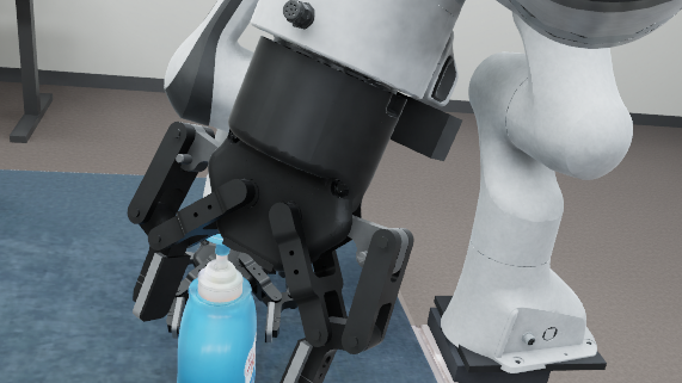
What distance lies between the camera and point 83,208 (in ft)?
4.032

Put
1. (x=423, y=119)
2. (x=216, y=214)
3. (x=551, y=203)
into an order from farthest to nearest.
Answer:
(x=551, y=203), (x=423, y=119), (x=216, y=214)

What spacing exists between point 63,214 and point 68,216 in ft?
0.039

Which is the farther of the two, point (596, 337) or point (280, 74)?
point (596, 337)

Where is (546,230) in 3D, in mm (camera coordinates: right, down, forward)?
(261, 50, 891)

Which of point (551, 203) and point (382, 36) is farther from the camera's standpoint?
point (551, 203)

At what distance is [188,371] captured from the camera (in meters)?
0.594

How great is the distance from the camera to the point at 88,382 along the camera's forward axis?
0.836 metres

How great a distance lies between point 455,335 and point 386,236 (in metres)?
0.694

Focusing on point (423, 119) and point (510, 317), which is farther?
point (510, 317)

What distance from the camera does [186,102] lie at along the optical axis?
76.9 cm

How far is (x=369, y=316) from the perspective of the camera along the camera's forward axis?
31.8cm

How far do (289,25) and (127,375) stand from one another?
0.663m

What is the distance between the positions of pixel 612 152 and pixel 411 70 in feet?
1.745

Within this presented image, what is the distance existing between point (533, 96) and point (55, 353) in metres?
0.645

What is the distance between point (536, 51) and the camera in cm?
79.3

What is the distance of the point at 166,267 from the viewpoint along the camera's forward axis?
1.226ft

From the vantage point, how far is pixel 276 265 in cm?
34.1

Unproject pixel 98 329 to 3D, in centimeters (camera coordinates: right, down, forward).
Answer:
(-31.0, 17.8, 92.8)

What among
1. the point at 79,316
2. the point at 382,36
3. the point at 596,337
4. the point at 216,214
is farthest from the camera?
the point at 596,337

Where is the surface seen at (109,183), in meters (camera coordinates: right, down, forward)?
(-0.422, -0.015, 1.330)

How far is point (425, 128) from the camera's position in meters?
0.377

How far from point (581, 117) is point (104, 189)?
0.876 meters
